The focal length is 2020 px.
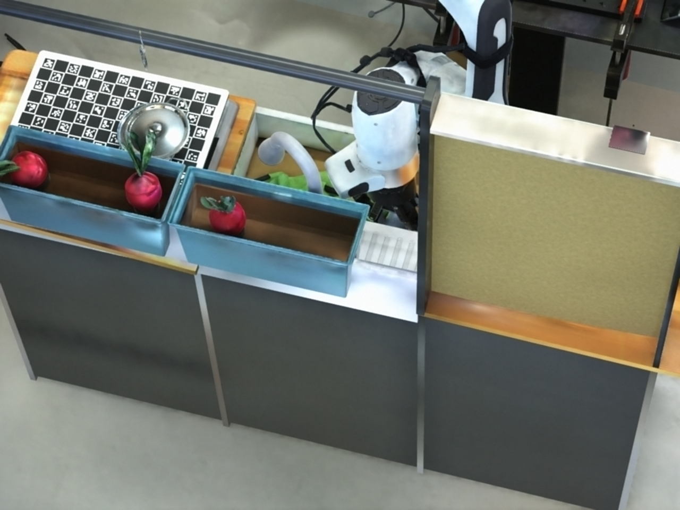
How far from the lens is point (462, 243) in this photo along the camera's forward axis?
2.726 metres

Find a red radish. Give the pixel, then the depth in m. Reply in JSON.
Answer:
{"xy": [35, 173], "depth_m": 2.808}

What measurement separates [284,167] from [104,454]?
64.1 centimetres

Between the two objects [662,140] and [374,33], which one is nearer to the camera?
[662,140]

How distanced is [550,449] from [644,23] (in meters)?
0.681

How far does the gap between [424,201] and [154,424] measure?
986 millimetres

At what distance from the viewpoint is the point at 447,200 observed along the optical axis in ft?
8.667

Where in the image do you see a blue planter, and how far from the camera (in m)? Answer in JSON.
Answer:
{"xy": [271, 243], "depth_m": 2.800}

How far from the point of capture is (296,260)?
9.029ft

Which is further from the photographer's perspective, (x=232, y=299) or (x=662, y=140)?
(x=232, y=299)

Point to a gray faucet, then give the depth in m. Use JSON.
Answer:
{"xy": [270, 155], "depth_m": 2.818}

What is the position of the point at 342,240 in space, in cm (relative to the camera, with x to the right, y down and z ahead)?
(0.4, -2.0, 280.0)

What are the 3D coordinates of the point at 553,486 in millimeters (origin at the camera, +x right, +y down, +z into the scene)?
(345, 375, 3259)

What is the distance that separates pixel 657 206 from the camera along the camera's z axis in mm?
2517

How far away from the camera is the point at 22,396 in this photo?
11.312ft

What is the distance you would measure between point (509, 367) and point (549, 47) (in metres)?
0.520

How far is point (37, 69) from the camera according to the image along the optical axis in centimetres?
303.1

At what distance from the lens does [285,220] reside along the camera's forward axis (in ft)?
9.242

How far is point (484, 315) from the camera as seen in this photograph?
112.34 inches

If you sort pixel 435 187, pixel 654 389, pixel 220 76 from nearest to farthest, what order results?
pixel 435 187, pixel 654 389, pixel 220 76
